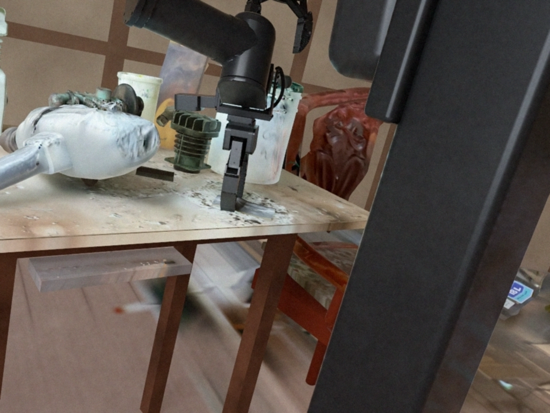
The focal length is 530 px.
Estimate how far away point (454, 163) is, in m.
0.621
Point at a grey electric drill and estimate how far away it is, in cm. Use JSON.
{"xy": [113, 136], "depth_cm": 73.7}
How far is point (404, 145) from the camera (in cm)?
67.0
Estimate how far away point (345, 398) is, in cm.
74.5
